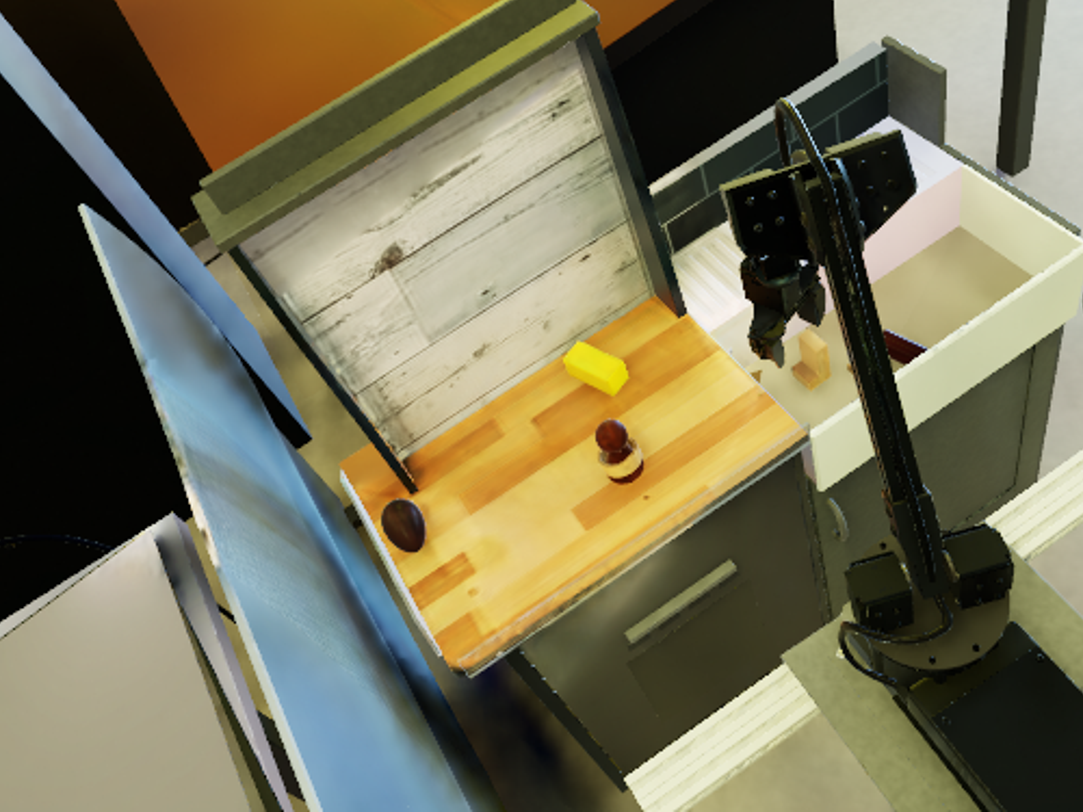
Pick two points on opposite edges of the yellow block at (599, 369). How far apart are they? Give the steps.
Physical size ≈ 6.7 cm
Edge pixels: (567, 354), (625, 381)
Size in the image = √((625 - 567)² + (381 - 354)²) = 64 px
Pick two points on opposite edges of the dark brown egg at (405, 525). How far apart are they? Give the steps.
Physical size ≈ 5.4 cm
Edge pixels: (385, 505), (424, 544)
Size in the image = √((424 - 385)² + (544 - 505)²) = 55 px
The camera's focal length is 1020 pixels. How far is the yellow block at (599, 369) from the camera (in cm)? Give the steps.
Distance from the camera = focal length · physical size / size in the image = 1020 · 6.7 / 64 = 106.8 cm
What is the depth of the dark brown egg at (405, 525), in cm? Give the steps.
Distance from the camera = focal length · physical size / size in the image = 1020 · 5.4 / 55 = 100.1 cm
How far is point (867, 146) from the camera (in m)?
0.576
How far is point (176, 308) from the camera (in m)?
1.241
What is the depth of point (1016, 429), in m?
1.241
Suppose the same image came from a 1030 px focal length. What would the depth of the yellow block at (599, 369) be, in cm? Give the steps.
Distance from the camera = focal length · physical size / size in the image = 1030 · 6.7 / 64 = 107.8 cm
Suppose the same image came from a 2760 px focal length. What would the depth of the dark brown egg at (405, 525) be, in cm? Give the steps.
Distance from the camera = focal length · physical size / size in the image = 2760 · 5.4 / 55 = 271.0 cm
